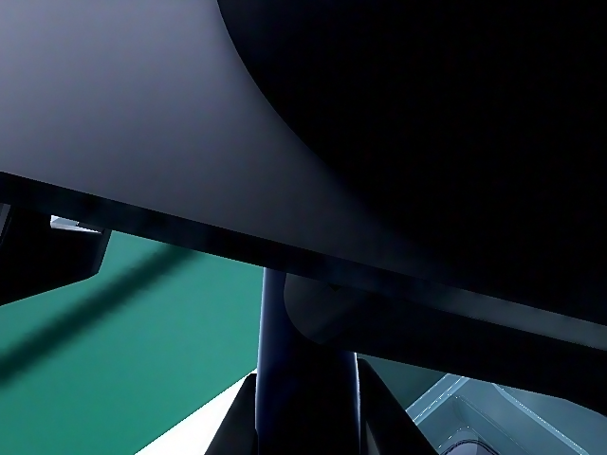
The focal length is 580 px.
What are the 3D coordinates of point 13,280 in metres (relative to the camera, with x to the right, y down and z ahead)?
(-0.036, 0.006, 0.072)

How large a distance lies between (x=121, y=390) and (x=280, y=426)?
33.1cm

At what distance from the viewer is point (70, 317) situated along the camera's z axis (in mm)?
500

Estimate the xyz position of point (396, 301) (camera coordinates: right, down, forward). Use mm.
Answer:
(8, 7, 52)

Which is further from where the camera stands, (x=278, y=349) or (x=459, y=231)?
(x=278, y=349)

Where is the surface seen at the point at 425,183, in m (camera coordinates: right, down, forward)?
(0.009, -0.003, 0.043)

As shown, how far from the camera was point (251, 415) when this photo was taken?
9.1 cm

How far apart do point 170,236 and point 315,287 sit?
20 mm

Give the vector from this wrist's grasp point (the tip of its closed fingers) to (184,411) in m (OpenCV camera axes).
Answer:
(-0.070, 0.076, 0.227)

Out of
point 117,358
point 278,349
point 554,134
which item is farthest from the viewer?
point 117,358

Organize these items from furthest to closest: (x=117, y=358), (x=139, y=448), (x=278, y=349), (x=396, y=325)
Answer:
(x=117, y=358) > (x=139, y=448) > (x=278, y=349) > (x=396, y=325)

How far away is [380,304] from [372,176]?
1.4 cm

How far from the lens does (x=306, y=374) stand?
0.09 meters

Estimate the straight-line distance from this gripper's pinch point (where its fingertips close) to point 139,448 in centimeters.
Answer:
25.8

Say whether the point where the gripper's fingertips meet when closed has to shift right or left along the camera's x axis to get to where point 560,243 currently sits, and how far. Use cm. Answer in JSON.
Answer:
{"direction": "right", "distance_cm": 2.0}

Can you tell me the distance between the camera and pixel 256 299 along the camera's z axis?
0.39m

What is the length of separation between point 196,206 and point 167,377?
0.35 metres

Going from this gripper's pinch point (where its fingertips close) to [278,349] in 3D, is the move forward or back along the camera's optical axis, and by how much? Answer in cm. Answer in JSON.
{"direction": "back", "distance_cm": 2.0}

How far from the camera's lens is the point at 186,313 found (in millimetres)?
420

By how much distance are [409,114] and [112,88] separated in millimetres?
22

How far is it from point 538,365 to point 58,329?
0.49 meters

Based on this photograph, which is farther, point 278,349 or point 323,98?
point 278,349

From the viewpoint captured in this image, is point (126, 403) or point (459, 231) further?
point (126, 403)

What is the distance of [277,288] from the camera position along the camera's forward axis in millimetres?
104

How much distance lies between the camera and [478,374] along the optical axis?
73 millimetres

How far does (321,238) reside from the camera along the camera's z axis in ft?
0.15

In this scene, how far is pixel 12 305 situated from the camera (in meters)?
0.58
